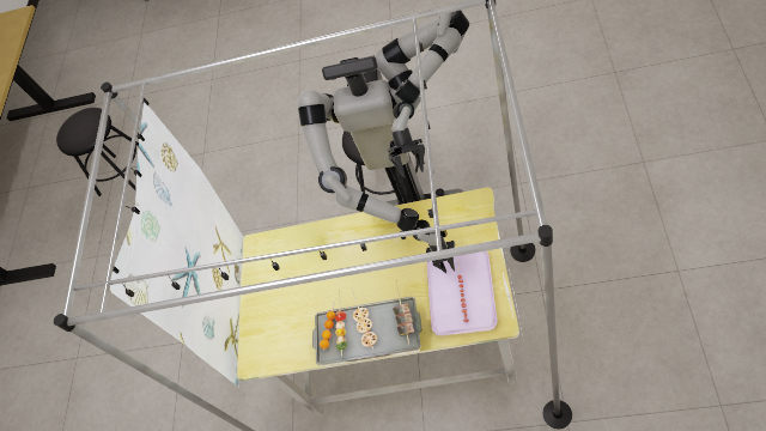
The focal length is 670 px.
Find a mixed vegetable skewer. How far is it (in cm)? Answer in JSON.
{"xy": [342, 341], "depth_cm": 228.1}
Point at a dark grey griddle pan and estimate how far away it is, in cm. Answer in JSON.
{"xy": [378, 315], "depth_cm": 232.2}
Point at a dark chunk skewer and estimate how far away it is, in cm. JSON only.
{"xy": [405, 321], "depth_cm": 227.0}
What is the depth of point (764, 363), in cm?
270.2
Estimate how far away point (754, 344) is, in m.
2.75
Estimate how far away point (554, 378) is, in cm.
233.7
